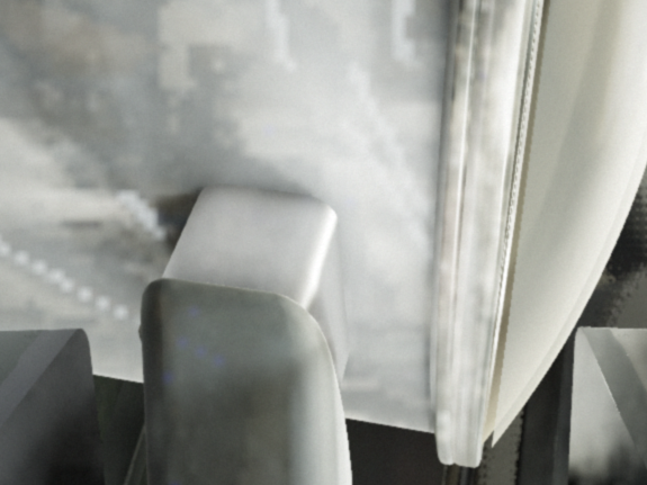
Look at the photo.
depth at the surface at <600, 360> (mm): 66
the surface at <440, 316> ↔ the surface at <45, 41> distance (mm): 46
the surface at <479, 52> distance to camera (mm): 79
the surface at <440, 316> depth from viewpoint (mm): 97
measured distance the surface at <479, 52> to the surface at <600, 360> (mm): 28
